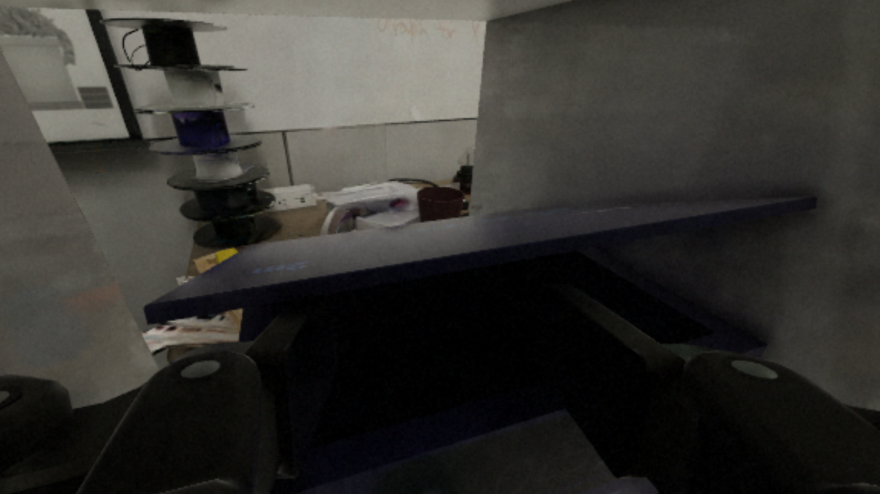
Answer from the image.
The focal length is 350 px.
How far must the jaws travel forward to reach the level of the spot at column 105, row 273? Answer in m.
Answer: 0.150 meters.
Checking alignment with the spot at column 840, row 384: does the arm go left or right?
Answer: I'm going with right.
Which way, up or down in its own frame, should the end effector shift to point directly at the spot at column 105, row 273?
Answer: Move the gripper down.
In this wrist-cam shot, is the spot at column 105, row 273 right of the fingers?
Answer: nope
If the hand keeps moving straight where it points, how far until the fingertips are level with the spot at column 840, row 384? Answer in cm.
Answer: I'd say 1.1 centimeters.
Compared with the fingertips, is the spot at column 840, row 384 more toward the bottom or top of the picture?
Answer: The spot at column 840, row 384 is closer to the bottom edge than the fingertips.
